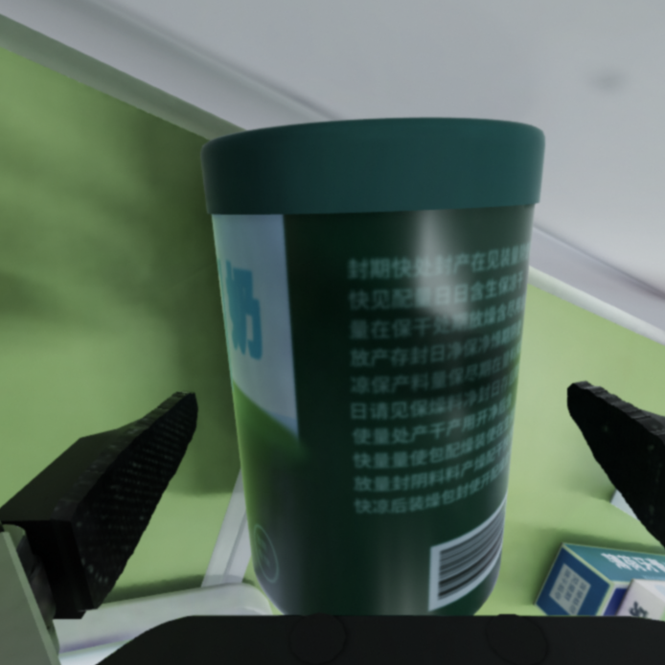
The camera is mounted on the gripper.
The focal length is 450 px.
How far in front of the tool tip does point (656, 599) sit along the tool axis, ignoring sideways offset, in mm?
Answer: 99 mm
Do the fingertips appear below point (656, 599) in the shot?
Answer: no
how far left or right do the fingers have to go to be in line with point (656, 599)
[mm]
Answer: 189 mm right
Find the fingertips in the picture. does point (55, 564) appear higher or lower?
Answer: lower
